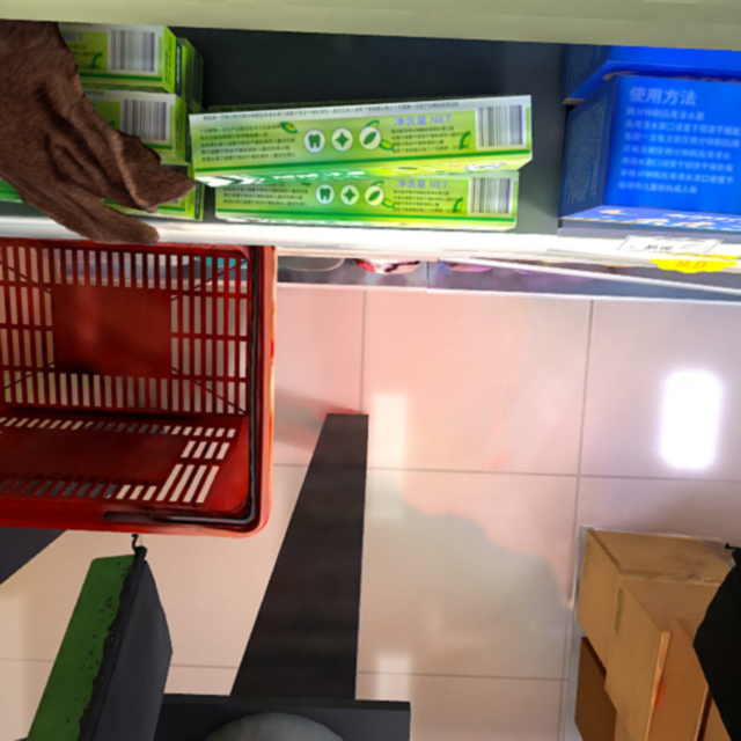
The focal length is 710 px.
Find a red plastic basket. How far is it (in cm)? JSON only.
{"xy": [125, 321], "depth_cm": 93.0}
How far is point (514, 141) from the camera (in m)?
0.389
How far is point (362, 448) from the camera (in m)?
1.549
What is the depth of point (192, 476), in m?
0.810
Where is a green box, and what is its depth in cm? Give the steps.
Position in the image: (309, 200)
Endpoints: (216, 216), (517, 199)
Apparent span = sqrt((517 - 216)^2 + (216 - 199)^2) = 301 px
True span ≈ 18.7 cm
Depth = focal length * true span / apparent span = 710 * 18.7 / 301 = 44.1 cm
